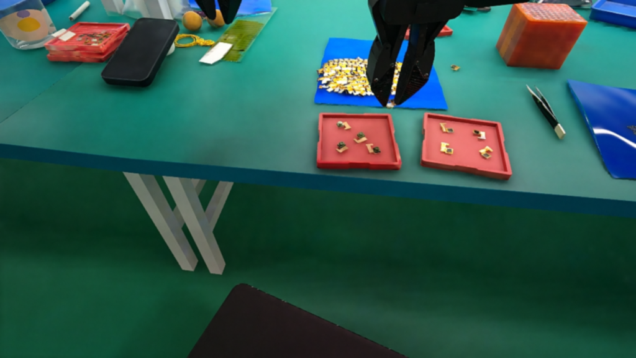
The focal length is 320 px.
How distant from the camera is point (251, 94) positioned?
0.50 metres

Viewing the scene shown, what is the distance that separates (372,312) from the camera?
3.295 ft

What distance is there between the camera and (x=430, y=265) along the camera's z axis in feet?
3.66

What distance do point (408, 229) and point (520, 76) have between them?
0.78m

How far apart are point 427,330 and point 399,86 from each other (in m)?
0.83

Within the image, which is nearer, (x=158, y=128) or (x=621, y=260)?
(x=158, y=128)

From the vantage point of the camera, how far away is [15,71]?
1.773 ft

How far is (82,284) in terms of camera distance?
1.07 meters

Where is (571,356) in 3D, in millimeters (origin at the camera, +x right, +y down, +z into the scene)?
(719, 502, 916)

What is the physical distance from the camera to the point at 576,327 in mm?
971

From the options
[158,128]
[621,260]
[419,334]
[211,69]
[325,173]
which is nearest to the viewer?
[325,173]

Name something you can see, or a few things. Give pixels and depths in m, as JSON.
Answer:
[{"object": "white paper slip", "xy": [209, 56], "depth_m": 0.580}, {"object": "black tweezers", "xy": [545, 109], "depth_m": 0.452}, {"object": "tray", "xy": [70, 42], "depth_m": 0.560}, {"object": "green film strip", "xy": [243, 32], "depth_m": 0.662}]

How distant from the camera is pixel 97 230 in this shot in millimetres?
1228

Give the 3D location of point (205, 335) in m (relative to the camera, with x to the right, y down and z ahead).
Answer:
(-0.237, 0.330, 0.684)

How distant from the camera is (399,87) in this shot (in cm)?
41.5

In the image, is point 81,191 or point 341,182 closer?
point 341,182

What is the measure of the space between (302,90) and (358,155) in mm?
176

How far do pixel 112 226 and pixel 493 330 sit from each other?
4.492 ft
